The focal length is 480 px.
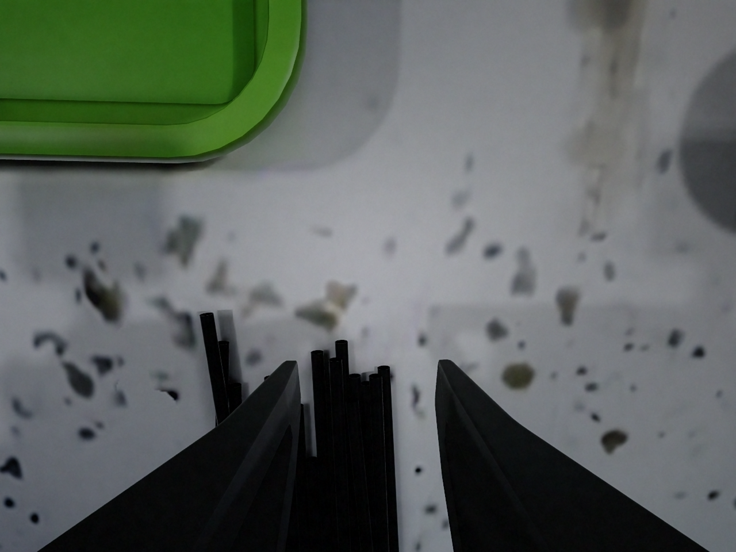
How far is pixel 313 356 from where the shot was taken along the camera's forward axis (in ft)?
0.583

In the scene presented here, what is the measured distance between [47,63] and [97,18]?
0.023m

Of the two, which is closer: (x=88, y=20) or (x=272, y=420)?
(x=272, y=420)

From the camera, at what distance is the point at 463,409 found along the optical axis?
86 mm

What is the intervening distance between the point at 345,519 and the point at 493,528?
4.22 inches

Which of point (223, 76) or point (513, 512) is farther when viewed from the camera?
point (223, 76)

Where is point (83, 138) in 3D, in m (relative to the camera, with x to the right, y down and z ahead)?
(-0.073, -0.035, 0.124)

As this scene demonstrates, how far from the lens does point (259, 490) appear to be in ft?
0.320

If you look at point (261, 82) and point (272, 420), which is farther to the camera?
point (261, 82)

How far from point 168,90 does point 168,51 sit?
12mm

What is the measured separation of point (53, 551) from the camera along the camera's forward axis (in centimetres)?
5.1

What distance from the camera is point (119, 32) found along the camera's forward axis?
15.8 cm

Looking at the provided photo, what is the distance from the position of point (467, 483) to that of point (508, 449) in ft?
0.106

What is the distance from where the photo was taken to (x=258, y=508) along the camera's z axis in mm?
95

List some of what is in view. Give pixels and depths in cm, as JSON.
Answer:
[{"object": "black straw", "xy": [223, 407], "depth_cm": 17.5}]

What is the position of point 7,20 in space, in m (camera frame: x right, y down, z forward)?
(-0.117, -0.083, 0.156)

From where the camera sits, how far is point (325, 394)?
18.1cm

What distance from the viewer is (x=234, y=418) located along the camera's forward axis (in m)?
0.081
